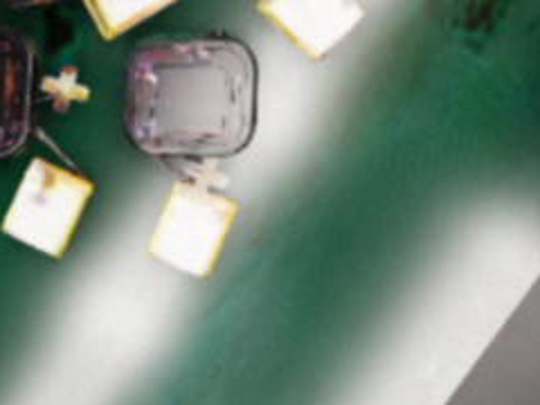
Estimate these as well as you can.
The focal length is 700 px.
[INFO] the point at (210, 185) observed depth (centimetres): 25
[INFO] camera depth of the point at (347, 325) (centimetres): 26
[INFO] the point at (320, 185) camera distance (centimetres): 26
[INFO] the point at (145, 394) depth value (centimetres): 26
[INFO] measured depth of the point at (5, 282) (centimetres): 25
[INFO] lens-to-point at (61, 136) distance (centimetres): 25
